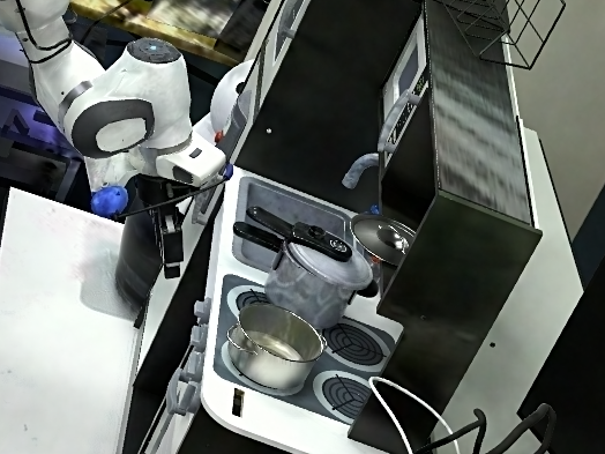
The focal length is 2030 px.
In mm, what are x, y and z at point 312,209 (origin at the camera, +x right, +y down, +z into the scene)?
(15, -26, 3082)

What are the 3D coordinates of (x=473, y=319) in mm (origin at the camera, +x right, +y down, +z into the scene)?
(211, 114, 2500)

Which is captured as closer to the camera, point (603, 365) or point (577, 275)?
point (603, 365)

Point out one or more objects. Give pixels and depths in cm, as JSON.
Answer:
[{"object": "silver metal pot", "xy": [285, 355], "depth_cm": 269.7}, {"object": "grey cookware", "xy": [316, 242], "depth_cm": 275.7}, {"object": "silver metal utensil", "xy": [370, 235], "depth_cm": 260.5}]

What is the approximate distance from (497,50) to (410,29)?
0.149 meters

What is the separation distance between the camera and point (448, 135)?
2.565 meters

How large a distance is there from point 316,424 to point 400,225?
0.285 meters

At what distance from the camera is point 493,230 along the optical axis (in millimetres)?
2439

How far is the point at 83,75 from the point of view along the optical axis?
8.648ft

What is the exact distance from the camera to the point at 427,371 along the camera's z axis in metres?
2.540

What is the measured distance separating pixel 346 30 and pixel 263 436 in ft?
2.340

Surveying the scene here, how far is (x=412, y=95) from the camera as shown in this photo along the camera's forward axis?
8.957ft

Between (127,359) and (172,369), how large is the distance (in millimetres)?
241

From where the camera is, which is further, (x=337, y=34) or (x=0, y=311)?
(x=0, y=311)

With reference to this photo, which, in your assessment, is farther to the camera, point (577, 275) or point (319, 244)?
point (577, 275)

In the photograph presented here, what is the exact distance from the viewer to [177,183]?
2.726 metres

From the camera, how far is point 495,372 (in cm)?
298.3

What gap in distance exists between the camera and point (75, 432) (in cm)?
326.5
